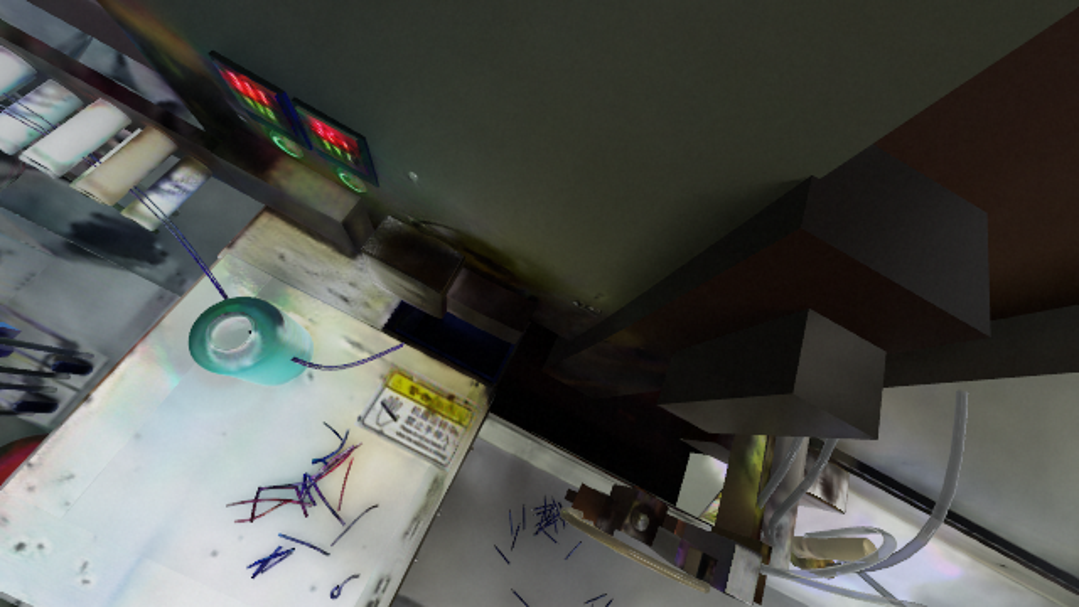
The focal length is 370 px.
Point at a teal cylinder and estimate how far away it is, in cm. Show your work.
Position in the image: (221, 326)
Edges: (242, 379), (262, 300)
Span in pixels = sqrt((262 - 242)^2 + (379 - 300)^2) = 81 px
True span: about 5.3 cm
Depth = focal length * true span / span in pixels = 370 * 5.3 / 81 = 24.2 cm
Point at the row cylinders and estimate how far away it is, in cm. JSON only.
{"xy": [147, 152], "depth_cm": 28.0}
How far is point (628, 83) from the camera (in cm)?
12.3
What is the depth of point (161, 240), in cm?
109.0
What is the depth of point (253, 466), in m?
0.274
